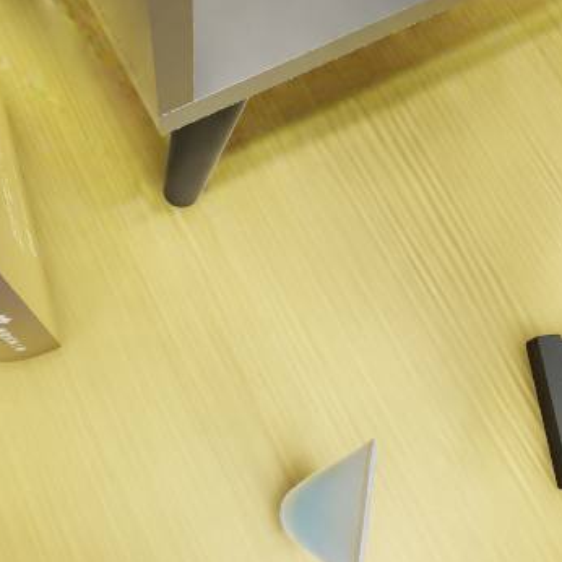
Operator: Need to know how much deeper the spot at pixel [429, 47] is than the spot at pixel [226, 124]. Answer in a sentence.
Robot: I'd say 12.5 cm.
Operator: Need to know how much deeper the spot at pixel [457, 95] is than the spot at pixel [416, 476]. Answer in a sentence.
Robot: I'd say 8.6 cm.
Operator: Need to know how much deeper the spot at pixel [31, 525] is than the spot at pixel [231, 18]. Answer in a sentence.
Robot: I'd say 4.2 cm.
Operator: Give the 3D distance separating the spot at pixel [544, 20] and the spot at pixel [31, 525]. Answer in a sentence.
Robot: I'd say 44.6 cm.
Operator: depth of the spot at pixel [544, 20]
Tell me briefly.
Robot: Around 46.8 cm.
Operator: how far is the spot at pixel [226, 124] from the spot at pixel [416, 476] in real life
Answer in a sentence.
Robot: The distance is about 21.1 cm.
